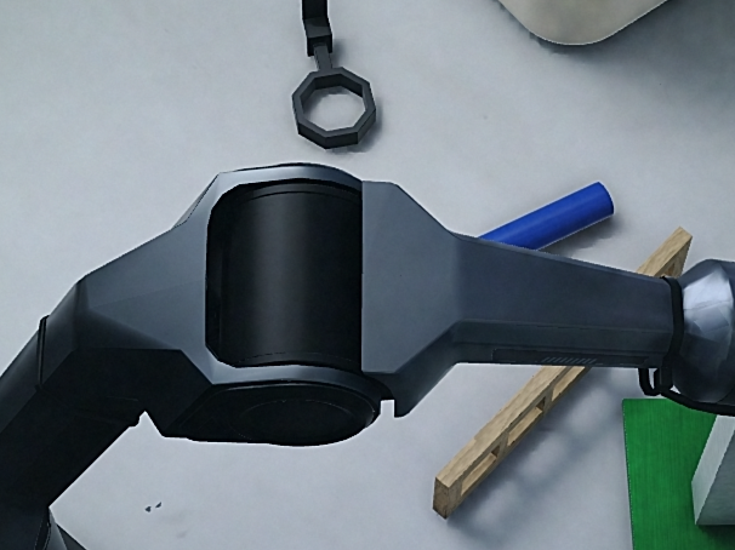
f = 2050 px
**what is distance of the pot holder at <358, 84> to the camera
Give it in meters. Roughly is fine. Tell me briefly.**
In camera coordinates, the pot holder at <358, 84> has a depth of 1.3 m.

**depth from camera for the trellis at <565, 377>
Give it in meters. Roughly is fine. Tell me briefly.**
In this image, the depth of the trellis at <565, 377> is roughly 1.2 m.

**what depth is the blue cylinder at <534, 230> at
Give it in meters. Roughly is fine. Tell me briefly.**
The depth of the blue cylinder at <534, 230> is 1.2 m.

